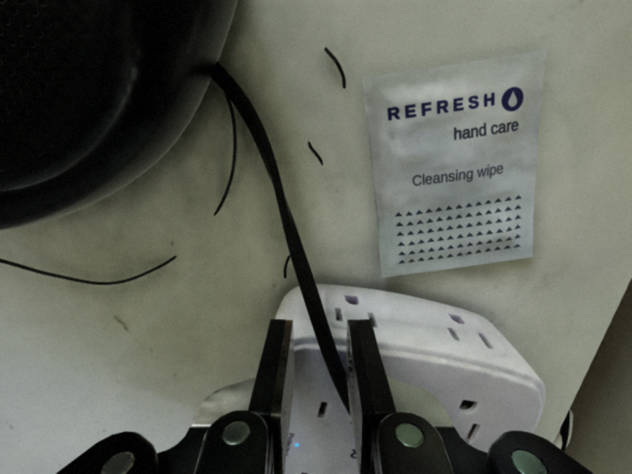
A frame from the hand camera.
### Is distance camera to the small white packet near (462, 183) smaller than 2 inches? True or false?
false

### Is distance camera to the spot at pixel (181, 34) smaller than 2 inches? True or false?
false

### Is distance camera to the spot at pixel (427, 312) smaller than 10 inches? True or false?
true

### Is distance camera to the spot at pixel (539, 58) smaller than 3 inches? True or false?
false

### Is distance camera to the spot at pixel (505, 166) smaller than 10 inches? True or false?
true

